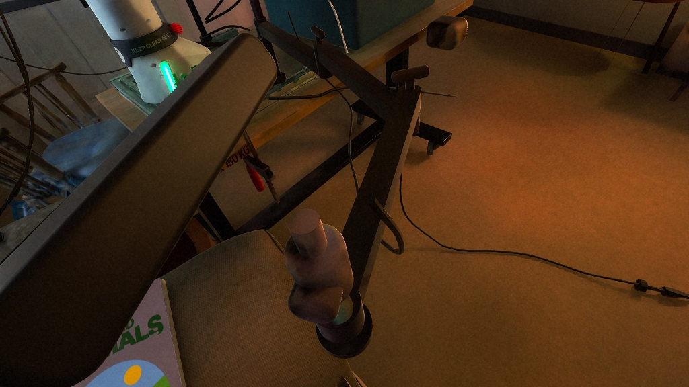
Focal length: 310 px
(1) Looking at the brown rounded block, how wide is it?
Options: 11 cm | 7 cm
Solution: 11 cm
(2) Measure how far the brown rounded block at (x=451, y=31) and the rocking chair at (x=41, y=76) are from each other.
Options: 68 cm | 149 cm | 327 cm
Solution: 149 cm
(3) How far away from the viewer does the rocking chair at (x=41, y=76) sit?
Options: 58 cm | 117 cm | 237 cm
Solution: 117 cm
